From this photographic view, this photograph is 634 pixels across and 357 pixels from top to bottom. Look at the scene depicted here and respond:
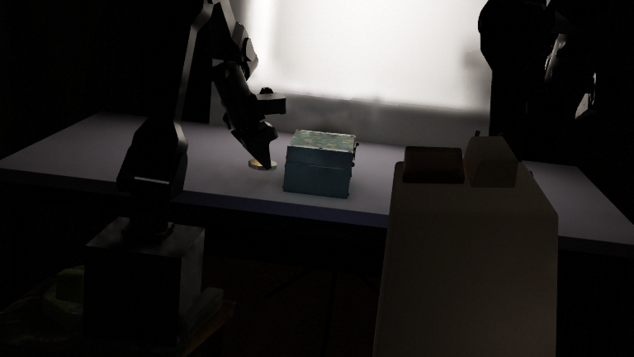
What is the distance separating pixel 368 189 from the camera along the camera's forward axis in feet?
5.150

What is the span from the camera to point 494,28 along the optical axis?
1012 millimetres

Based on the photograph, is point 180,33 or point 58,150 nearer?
point 180,33

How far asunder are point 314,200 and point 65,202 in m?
0.470

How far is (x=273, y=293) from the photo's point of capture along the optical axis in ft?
9.265

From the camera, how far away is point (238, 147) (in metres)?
1.805

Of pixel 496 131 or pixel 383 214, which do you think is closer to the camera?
pixel 496 131

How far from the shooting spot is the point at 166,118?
117.4 centimetres

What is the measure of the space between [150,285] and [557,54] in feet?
2.327

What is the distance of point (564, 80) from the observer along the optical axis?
1.311m

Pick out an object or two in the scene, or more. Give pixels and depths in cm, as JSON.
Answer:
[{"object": "brown rectangular block", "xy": [436, 159], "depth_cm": 84.3}, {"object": "teal patterned box", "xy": [306, 169], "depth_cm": 148.0}]

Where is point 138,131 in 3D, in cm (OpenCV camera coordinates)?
(-26.1, -6.8, 117.3)

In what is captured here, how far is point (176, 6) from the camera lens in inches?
46.79

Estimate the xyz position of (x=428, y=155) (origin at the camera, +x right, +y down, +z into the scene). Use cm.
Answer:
(11.9, -2.4, 85.6)

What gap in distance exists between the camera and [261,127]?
4.785 feet

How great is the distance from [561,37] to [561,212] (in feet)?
1.366

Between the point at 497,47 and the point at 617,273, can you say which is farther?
the point at 617,273
